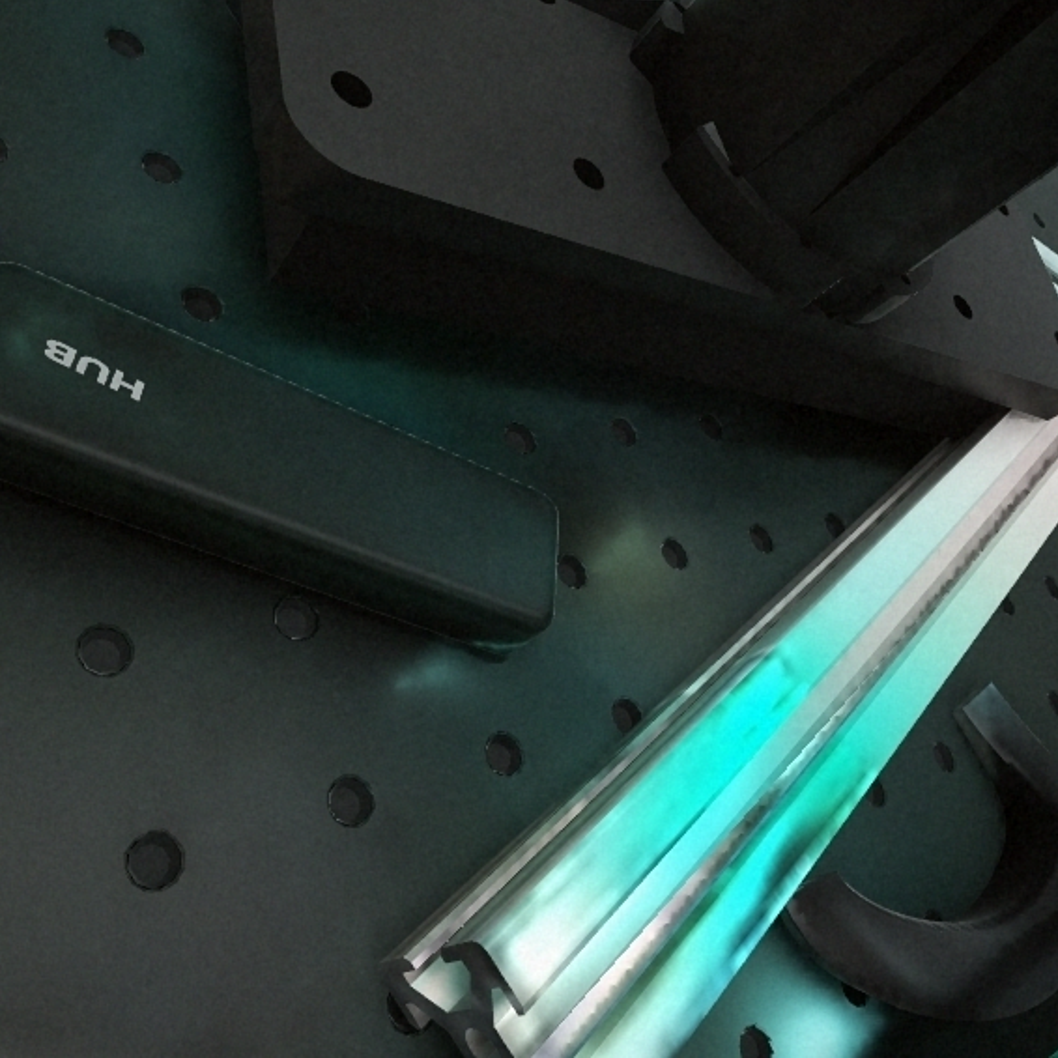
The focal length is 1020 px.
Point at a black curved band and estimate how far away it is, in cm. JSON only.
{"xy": [1017, 950], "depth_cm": 17.1}
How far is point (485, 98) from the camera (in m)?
0.15
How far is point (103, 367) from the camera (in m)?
0.12
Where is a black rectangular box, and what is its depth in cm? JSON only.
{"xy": [236, 483], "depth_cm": 12.7}
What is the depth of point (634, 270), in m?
0.16
